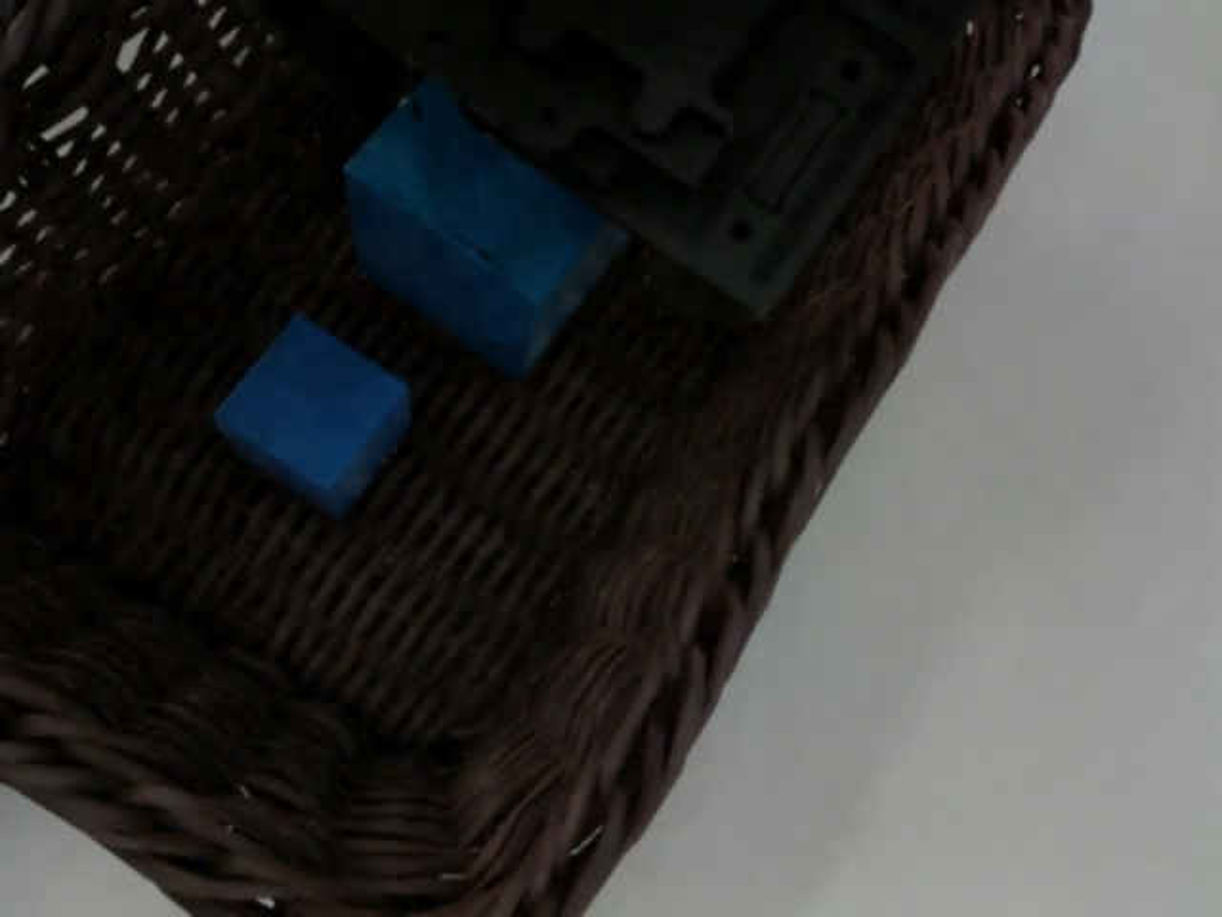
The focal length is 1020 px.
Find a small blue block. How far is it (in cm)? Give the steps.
Position in the image: (306, 392)
Endpoints: (249, 370), (383, 460)
Span in the image = sqrt((383 - 249)^2 + (460 - 370)^2) = 161 px
Actual span ≈ 3.6 cm
Distance = focal length * actual span / span in the image = 1020 * 3.6 / 161 = 22.8 cm
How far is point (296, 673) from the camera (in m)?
0.235
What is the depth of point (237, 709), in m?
0.207
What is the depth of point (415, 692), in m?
0.234
